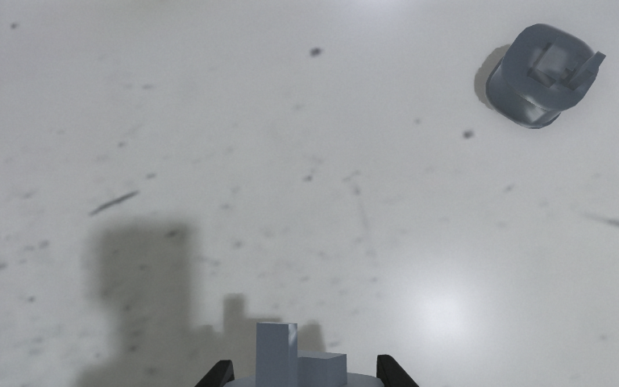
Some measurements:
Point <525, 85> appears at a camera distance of 6 inches.
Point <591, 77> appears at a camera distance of 6 inches.
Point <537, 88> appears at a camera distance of 6 inches.
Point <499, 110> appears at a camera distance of 7 inches.
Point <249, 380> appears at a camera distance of 4 inches.
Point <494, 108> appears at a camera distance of 7 inches.
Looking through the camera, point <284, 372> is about 3 inches away.
